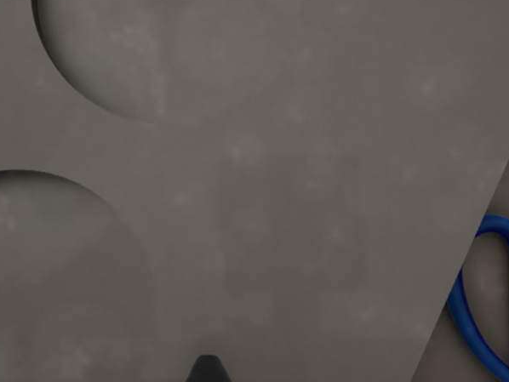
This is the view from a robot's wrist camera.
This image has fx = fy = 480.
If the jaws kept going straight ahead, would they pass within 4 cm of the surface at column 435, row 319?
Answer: No
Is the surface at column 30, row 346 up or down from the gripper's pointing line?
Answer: Down
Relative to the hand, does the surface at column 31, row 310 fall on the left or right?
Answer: Left
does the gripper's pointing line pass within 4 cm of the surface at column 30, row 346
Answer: No
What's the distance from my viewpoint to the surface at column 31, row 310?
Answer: 15 cm
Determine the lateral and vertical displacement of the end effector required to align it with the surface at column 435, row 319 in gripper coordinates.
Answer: 7 cm right; 1 cm down
